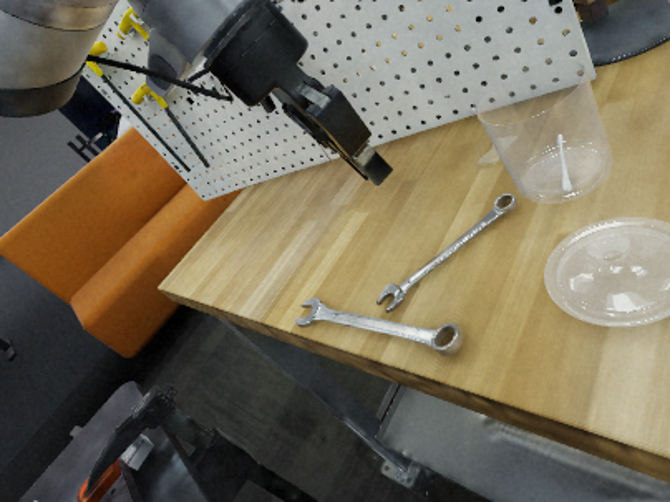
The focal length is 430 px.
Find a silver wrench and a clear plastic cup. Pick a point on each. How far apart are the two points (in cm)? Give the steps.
Silver wrench: at (450, 251), depth ~ 40.9 cm
Clear plastic cup: at (539, 116), depth ~ 32.4 cm
Difference across the image ~ 11.7 cm
Depth difference = 40.9 - 32.4 = 8.5 cm
Distance = sqrt(difference across the image**2 + depth difference**2) = sqrt(11.7**2 + 8.5**2) = 14.5 cm
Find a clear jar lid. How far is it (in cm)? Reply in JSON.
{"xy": [644, 251], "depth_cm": 28.6}
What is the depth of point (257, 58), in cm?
32.4
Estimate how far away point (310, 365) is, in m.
0.869
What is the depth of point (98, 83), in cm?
85.4
